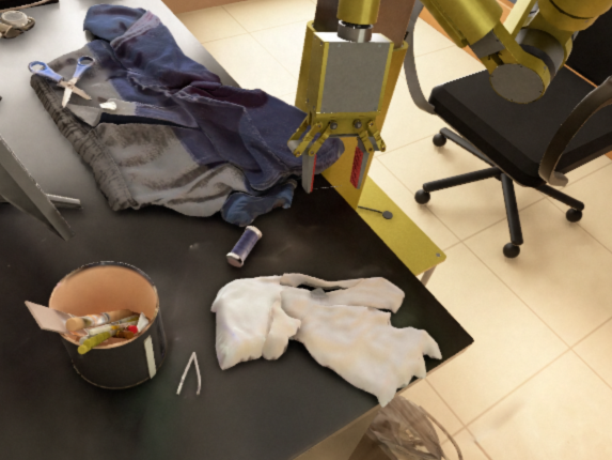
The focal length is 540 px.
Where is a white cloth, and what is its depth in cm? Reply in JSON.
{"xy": [375, 358], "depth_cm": 61.4}
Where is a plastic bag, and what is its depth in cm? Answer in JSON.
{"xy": [405, 433], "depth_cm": 106.5}
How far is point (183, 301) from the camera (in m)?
0.64
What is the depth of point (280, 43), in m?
2.43
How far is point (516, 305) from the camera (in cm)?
166.7
